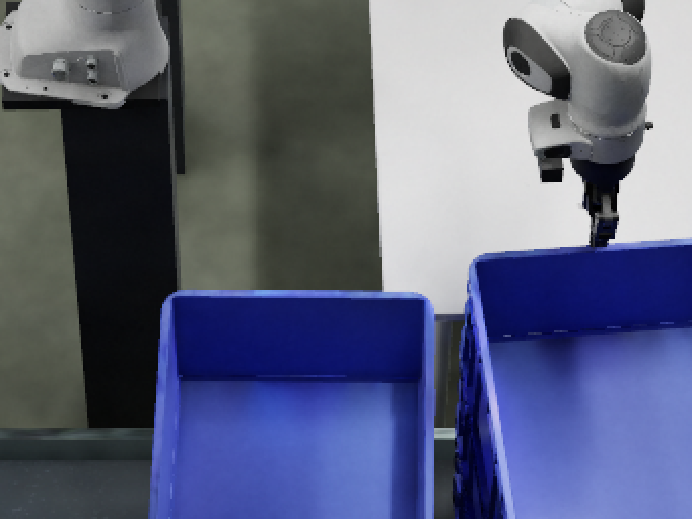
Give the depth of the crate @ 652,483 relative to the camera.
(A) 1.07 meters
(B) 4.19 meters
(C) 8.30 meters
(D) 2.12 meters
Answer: (B) 4.19 meters
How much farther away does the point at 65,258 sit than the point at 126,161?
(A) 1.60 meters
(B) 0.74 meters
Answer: (B) 0.74 meters
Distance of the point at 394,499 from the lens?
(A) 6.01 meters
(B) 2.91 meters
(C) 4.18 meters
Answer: (C) 4.18 meters
